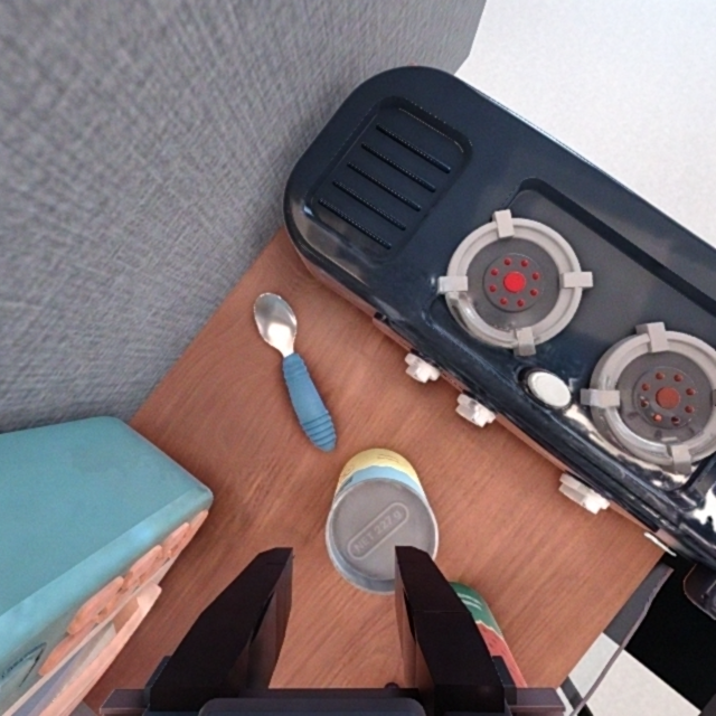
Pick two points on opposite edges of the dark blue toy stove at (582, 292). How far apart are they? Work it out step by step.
Physical size ≈ 17.4 cm
Endpoints: (477, 425), (653, 205)
Apparent size = √((653 - 477)² + (425 - 205)²) = 282 px
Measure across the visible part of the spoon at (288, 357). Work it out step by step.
Physical size ≈ 13.1 cm
Endpoints: (266, 293), (321, 449)
Apparent size = √((321 - 266)² + (449 - 293)²) = 165 px
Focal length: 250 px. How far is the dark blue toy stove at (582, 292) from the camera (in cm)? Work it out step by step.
Distance from the camera = focal length × physical size / apparent size = 250 × 17.4 / 282 = 15.4 cm
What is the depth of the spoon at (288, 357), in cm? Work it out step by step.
Distance from the camera = focal length × physical size / apparent size = 250 × 13.1 / 165 = 19.8 cm
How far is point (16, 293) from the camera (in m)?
0.110
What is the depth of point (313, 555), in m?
0.202
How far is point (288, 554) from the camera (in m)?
0.090
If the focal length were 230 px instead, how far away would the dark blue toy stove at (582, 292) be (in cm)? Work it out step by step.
Distance from the camera = focal length × physical size / apparent size = 230 × 17.4 / 282 = 14.2 cm
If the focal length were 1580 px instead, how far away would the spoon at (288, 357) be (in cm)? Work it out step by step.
Distance from the camera = focal length × physical size / apparent size = 1580 × 13.1 / 165 = 125.4 cm
